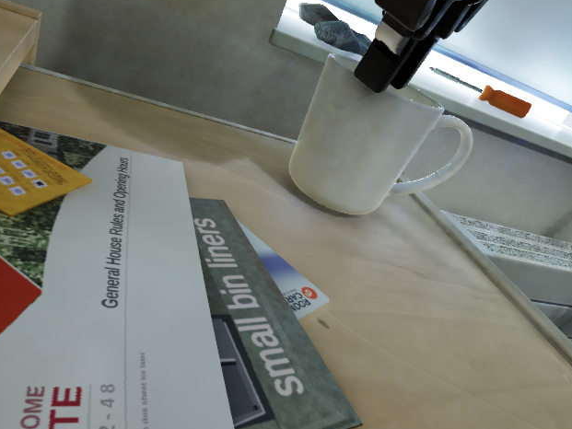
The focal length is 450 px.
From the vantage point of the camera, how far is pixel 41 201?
8.20 inches

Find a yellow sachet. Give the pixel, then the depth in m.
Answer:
[15, 192], 0.206 m

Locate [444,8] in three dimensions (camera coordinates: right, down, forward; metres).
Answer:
(0.083, -0.108, 0.239)

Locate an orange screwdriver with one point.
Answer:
(515, 108)

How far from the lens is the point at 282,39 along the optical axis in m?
0.509

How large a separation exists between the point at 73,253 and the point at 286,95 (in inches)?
16.29

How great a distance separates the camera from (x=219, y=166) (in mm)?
338

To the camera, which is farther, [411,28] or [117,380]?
[411,28]

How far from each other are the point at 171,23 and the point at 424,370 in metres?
0.422

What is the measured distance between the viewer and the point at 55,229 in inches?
7.83

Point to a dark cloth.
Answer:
[325,26]

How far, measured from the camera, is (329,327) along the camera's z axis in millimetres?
228

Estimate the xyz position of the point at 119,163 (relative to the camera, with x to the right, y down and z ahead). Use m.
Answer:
(-0.099, -0.030, 0.267)

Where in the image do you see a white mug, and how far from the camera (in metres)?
(359,146), 0.308 metres

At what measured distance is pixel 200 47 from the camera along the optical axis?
500 millimetres

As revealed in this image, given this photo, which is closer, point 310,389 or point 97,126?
point 310,389

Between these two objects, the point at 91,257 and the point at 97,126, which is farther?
the point at 97,126

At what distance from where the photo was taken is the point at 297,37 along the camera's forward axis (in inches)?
20.47

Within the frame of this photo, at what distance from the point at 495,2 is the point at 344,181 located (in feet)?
2.890

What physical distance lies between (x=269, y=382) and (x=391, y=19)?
19.2 cm

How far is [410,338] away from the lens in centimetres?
24.8
